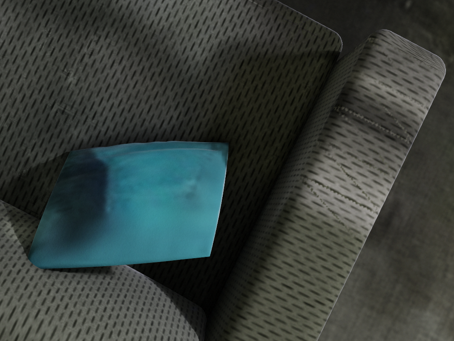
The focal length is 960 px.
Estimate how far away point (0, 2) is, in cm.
147.1
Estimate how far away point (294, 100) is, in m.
1.54
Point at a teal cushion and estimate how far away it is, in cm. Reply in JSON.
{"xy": [149, 183], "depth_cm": 135.1}
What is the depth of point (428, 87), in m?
1.38
